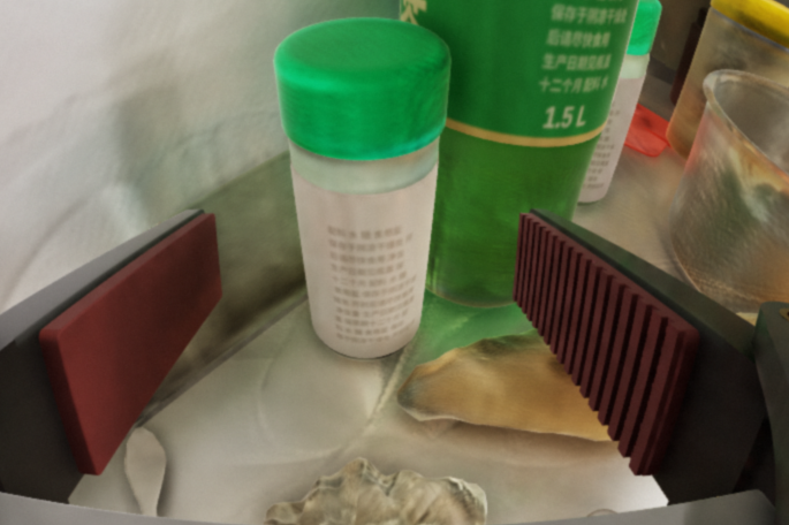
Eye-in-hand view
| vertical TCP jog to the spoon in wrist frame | down by 5 inches |
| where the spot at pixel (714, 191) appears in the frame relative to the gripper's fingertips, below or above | above |
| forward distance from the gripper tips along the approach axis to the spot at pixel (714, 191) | 6 inches |
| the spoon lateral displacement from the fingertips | left by 4 inches |
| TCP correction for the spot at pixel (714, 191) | right by 8 inches and up by 0 inches |
